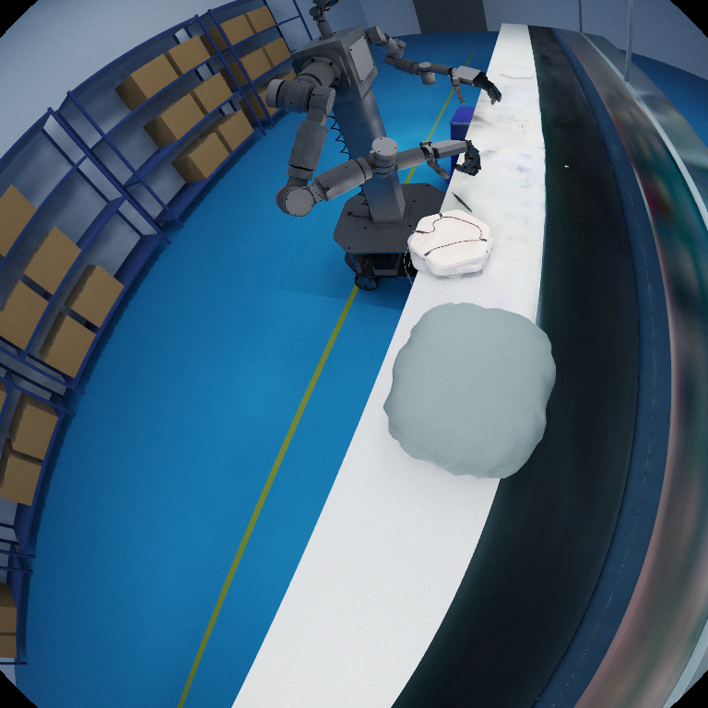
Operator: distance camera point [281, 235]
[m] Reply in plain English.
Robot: Somewhere near 2.318 m.
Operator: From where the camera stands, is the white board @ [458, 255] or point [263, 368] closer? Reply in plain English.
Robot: I'd say the white board @ [458, 255].
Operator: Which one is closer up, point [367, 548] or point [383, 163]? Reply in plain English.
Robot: Closer: point [367, 548]
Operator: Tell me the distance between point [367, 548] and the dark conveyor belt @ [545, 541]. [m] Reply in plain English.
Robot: About 0.373 m apart.
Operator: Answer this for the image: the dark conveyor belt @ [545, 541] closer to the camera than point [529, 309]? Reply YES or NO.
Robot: YES
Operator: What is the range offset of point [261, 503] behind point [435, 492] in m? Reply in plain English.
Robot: About 0.831 m.
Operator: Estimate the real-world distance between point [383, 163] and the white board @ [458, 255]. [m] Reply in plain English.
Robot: It's about 0.312 m.
